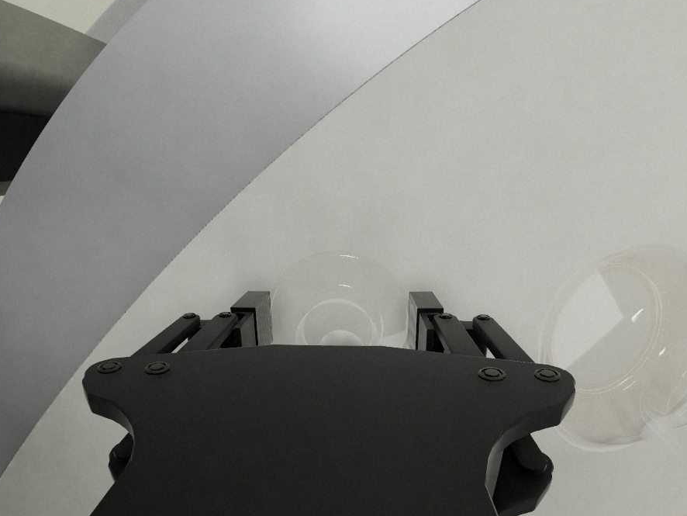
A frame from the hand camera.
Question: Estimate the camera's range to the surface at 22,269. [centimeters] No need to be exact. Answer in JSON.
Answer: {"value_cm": 17}

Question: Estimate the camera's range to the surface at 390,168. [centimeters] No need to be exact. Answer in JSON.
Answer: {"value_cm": 14}

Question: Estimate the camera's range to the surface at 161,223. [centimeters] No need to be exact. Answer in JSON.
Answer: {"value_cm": 16}

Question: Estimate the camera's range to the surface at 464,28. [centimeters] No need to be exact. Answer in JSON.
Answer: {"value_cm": 13}

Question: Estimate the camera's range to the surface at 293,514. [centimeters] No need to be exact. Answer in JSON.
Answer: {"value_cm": 3}

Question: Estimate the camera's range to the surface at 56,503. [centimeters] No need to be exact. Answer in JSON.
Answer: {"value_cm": 20}

